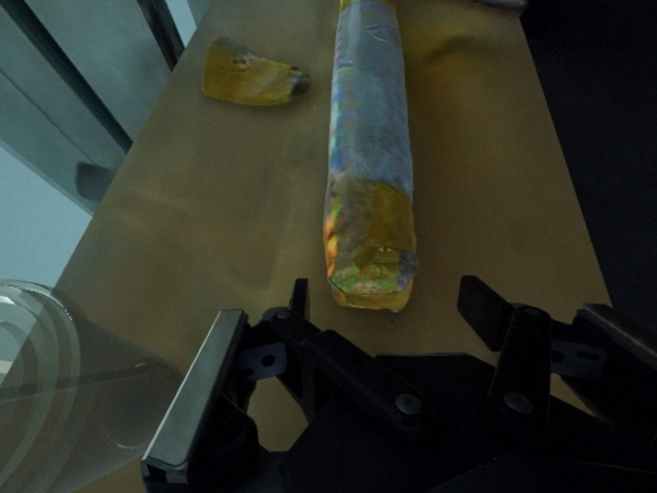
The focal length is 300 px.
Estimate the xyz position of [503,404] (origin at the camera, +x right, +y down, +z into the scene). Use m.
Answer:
(0.040, 0.036, 0.068)

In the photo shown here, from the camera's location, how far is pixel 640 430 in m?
0.087

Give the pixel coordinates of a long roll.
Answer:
(359, 95)

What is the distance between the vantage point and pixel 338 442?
0.217 feet

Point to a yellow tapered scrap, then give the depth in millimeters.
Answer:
(228, 69), 342 millimeters

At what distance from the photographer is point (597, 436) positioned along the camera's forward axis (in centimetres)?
6.8

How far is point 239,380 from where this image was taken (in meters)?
0.107

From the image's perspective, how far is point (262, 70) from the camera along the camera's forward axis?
34.9 centimetres

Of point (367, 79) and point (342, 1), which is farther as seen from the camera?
point (342, 1)

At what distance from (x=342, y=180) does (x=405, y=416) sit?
0.591 ft

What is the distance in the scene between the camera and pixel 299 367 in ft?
0.387

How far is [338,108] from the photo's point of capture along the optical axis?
267 mm

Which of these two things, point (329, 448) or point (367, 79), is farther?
point (367, 79)

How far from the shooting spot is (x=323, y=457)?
0.063 meters

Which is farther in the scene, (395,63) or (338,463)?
(395,63)

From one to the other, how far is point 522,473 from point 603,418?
99 millimetres

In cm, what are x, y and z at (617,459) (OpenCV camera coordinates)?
(6.0, 4.5, 6.2)

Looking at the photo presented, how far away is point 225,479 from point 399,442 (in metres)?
0.038

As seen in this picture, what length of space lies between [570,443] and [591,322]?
2.29 inches
